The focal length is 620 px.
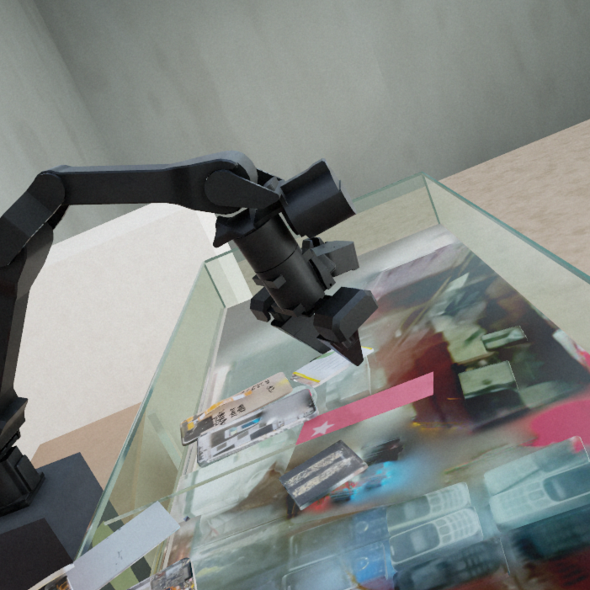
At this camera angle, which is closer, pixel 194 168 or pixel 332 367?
pixel 194 168

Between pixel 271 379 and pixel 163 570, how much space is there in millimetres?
321

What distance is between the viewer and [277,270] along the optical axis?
655mm

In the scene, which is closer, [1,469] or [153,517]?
[153,517]

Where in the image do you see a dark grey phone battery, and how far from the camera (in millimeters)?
[337,465], 599 millimeters

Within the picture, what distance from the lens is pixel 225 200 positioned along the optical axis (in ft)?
2.02

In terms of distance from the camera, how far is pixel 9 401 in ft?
2.55

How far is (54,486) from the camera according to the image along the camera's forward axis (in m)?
0.81

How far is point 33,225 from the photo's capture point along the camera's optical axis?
0.64 meters

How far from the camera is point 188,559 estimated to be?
1.832 feet

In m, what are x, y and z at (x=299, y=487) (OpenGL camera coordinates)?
(0.004, -0.184, -0.591)

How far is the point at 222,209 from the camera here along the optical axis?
62.8cm

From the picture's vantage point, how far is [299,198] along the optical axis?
62.7cm

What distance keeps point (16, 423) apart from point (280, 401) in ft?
1.12

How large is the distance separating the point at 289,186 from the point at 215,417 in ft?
1.09

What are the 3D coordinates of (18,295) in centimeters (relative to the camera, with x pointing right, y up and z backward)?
(-31.3, 0.0, -69.5)

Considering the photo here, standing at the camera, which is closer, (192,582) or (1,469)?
(192,582)

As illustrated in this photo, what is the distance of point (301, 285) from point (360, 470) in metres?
0.20

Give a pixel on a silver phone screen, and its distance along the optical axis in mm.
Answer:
(71, 584), 599 mm
